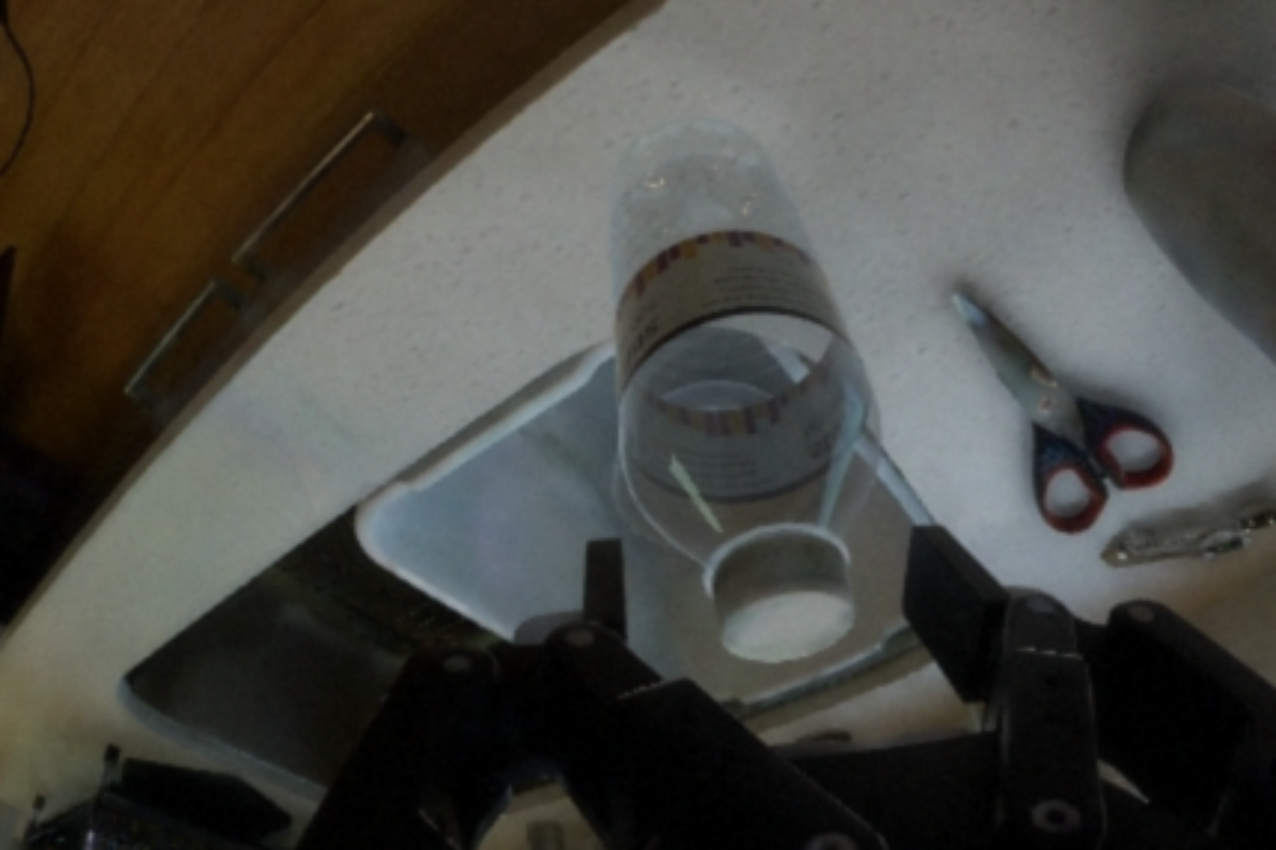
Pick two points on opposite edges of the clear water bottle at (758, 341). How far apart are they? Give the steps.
Real size ≈ 5.9 cm
Opposite edges: (616, 379), (844, 319)
Size in the image = √((844 - 616)² + (379 - 319)²) = 236 px
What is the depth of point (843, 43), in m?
0.247
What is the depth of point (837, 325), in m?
0.186
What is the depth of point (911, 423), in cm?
38.5
